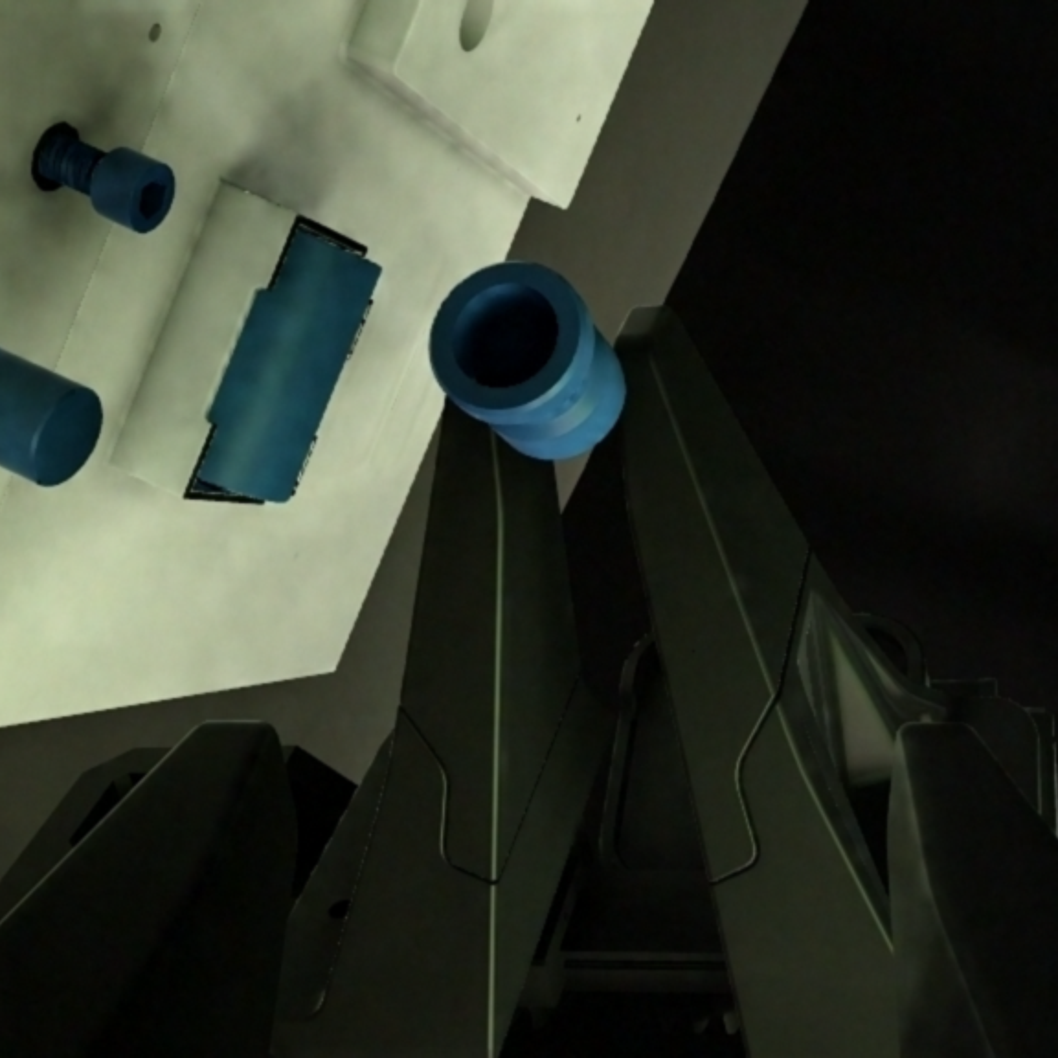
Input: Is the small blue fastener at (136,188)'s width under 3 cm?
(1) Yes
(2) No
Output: (1)
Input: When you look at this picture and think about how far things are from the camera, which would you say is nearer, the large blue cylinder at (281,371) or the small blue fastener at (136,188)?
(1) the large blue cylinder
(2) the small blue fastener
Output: (2)
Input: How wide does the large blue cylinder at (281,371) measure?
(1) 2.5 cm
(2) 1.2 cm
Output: (1)
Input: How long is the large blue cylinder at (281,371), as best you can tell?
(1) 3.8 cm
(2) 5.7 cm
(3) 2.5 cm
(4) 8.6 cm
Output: (2)
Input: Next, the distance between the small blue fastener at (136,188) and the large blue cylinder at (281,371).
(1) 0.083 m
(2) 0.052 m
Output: (1)
